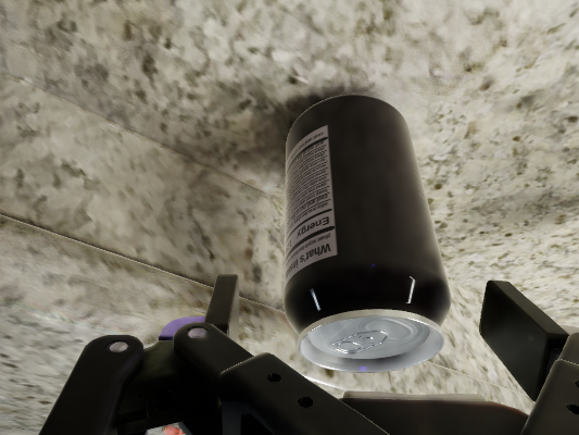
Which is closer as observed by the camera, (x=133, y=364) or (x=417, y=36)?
(x=133, y=364)

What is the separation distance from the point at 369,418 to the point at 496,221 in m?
0.255

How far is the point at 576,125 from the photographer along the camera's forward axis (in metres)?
0.243

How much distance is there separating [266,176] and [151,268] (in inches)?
3.97

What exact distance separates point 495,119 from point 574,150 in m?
0.056

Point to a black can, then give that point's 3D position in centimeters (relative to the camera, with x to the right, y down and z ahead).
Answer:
[381, 281], at (3.2, 2.2, 15.3)

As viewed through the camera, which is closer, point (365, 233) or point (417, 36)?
point (365, 233)

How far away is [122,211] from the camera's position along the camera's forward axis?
214 mm

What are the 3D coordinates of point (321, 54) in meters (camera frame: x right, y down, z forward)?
(0.015, -0.077, 0.209)

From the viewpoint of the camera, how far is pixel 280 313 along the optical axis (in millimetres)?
231

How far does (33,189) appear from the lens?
7.59 inches

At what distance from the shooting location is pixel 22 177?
0.631ft

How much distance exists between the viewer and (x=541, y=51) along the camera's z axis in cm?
20.9

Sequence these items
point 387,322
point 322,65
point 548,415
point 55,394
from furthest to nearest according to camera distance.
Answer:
point 55,394
point 322,65
point 387,322
point 548,415

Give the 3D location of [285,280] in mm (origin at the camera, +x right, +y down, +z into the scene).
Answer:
(-2, 26, 181)

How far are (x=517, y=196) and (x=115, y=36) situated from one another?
25.1 centimetres

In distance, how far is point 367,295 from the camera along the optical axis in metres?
0.153

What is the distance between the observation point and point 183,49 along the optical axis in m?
0.207
